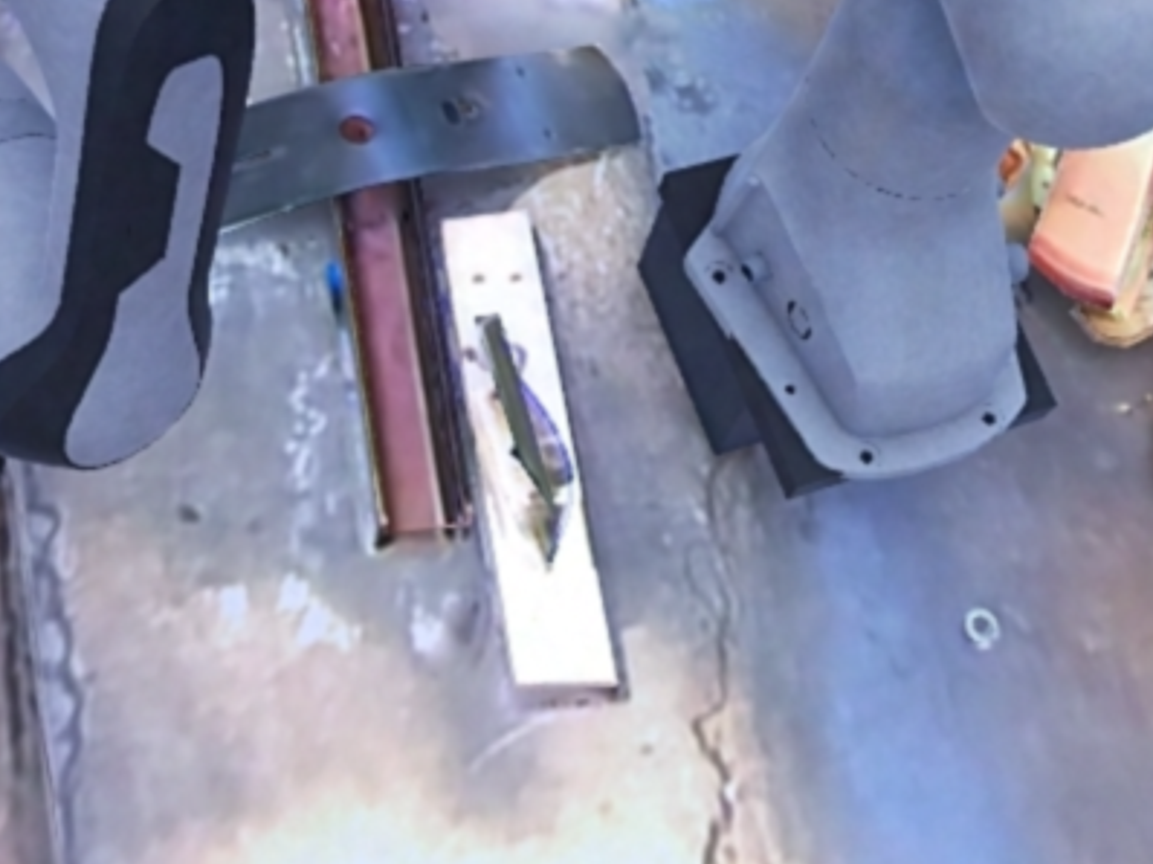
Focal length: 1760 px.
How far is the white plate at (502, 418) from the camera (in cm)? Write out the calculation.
True size: about 31.4 cm
Edge pixels: (475, 215), (566, 686)
Size in the image = sqrt((566 - 475)^2 + (686 - 215)^2) = 480 px
Depth = focal length * true size / size in the image = 1760 * 31.4 / 480 = 115.1 cm
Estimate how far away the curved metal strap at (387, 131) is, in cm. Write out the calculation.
True size: about 26.1 cm
Edge pixels: (252, 162), (625, 79)
Size in the image = sqrt((625 - 252)^2 + (162 - 79)^2) = 382 px
Depth = focal length * true size / size in the image = 1760 * 26.1 / 382 = 120.3 cm
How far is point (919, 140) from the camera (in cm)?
83.6
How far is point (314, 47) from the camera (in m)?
1.136
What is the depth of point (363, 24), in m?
1.170
